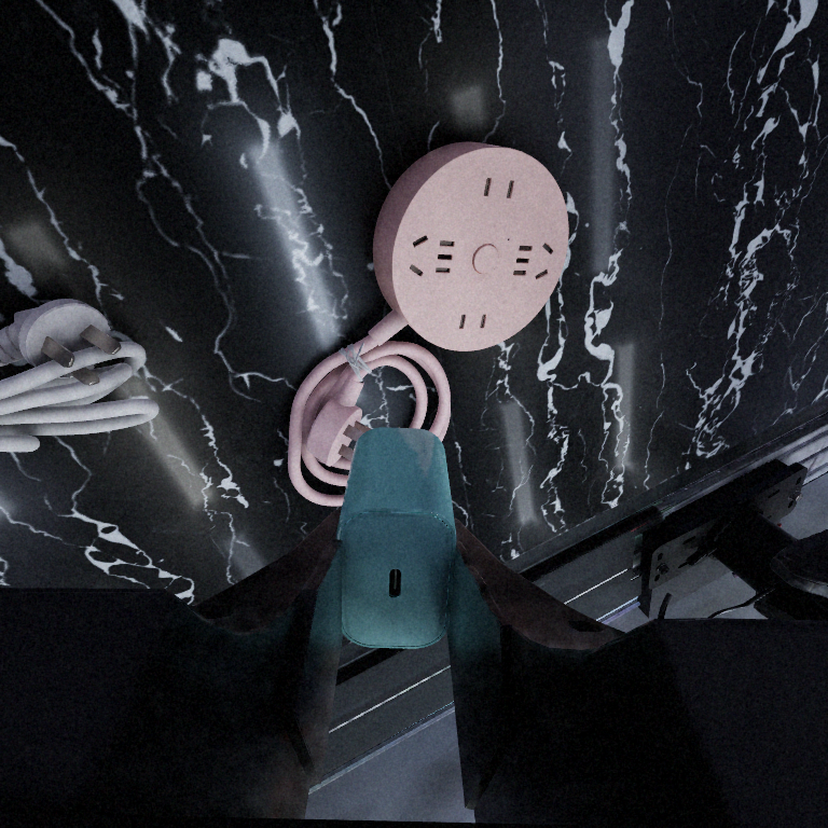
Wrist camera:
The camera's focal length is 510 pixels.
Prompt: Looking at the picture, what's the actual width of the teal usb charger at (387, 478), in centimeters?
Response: 2.7 centimeters

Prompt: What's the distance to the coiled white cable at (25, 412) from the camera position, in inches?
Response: 7.9 inches

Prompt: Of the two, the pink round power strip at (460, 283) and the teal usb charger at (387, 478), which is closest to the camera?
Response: the teal usb charger

